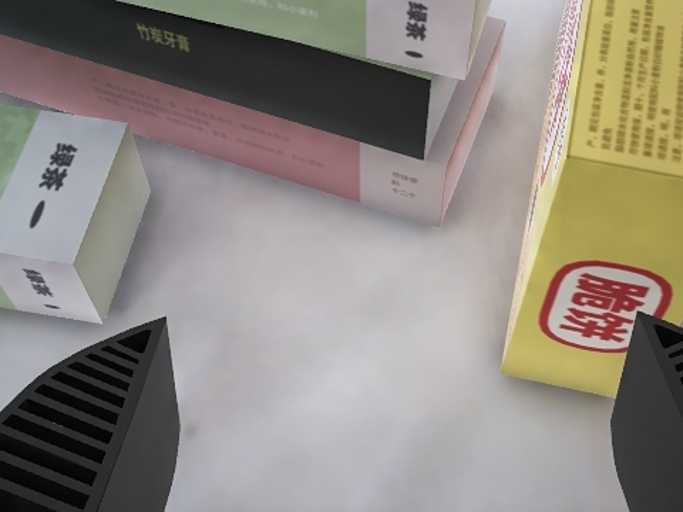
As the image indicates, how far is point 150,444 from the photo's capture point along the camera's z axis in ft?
0.445

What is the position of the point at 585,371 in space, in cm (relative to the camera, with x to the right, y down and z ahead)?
(7.4, 3.5, 28.8)

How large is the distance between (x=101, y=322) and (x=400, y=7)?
14.2 cm

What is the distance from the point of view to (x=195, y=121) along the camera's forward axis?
33.4cm

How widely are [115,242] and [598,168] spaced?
6.62 inches

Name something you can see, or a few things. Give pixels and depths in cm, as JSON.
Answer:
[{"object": "green box", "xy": [39, 194], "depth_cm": 29.6}, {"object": "pink box", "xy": [426, 188], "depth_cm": 31.6}]

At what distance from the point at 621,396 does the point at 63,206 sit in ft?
0.647

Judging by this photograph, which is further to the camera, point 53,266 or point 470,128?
point 470,128

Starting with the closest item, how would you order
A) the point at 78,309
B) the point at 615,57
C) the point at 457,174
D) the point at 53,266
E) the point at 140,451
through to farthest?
the point at 140,451
the point at 615,57
the point at 53,266
the point at 78,309
the point at 457,174

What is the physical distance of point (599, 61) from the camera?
220 millimetres

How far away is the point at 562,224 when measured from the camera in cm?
22.7

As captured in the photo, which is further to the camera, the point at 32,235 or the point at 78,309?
the point at 78,309

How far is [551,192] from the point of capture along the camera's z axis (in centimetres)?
22.8

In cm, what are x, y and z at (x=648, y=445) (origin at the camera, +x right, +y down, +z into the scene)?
(4.4, 2.7, 13.5)

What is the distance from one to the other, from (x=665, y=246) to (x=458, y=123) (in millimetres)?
103

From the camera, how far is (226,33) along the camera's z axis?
0.287 m

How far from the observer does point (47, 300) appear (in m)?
0.307

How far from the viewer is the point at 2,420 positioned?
0.125 meters
